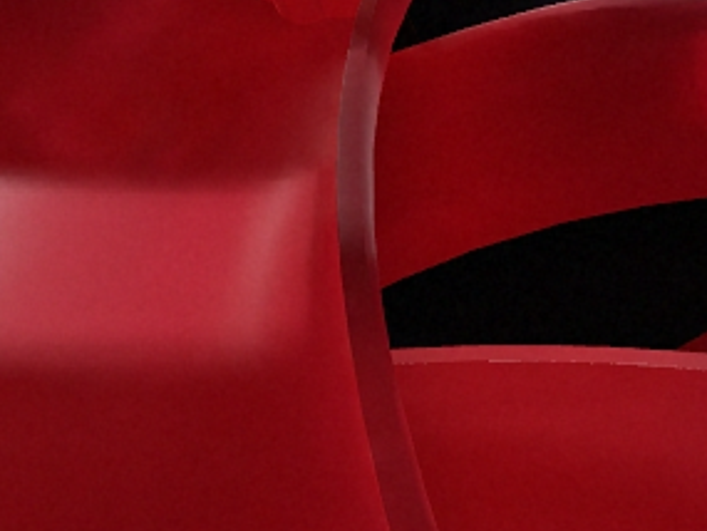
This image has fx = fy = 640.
Please tell me the depth of the spot at 35,38 as seen from the camera.
[a] 36 mm
[b] 153 mm
[c] 74 mm
Answer:
[c]
Taking depth into account, what's the distance between the spot at 658,3 and the spot at 596,460?
[a] 61 mm
[b] 113 mm
Answer:
[a]
Need the closer of the spot at 596,460 and the spot at 413,251 to the camera.
[a] the spot at 413,251
[b] the spot at 596,460
Answer:
[b]
Can you tell how far the spot at 8,499 is from the camera?
[a] 76 mm
[b] 116 mm
[c] 50 mm
Answer:
[c]
quick check: the spot at 685,152 or the spot at 162,435 closer to cam?
[a] the spot at 162,435
[b] the spot at 685,152
Answer:
[a]
Need depth of the spot at 658,3 from the camera.
[a] 43 mm
[b] 77 mm
Answer:
[b]
